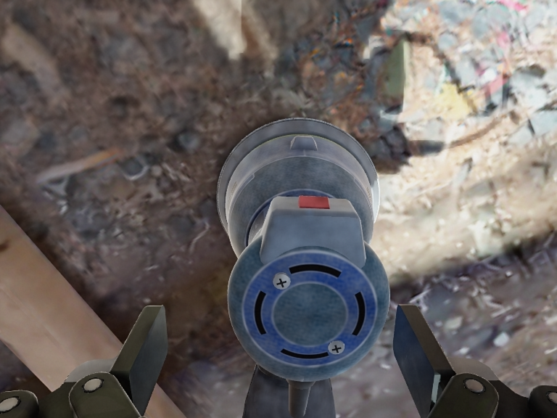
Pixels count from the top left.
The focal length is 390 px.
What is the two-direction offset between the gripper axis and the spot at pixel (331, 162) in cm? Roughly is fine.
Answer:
3 cm to the right, then 4 cm up
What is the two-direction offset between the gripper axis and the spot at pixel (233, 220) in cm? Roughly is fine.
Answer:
3 cm to the left, then 1 cm up
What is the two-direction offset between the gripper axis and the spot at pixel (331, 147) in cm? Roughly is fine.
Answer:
3 cm to the right, then 5 cm up
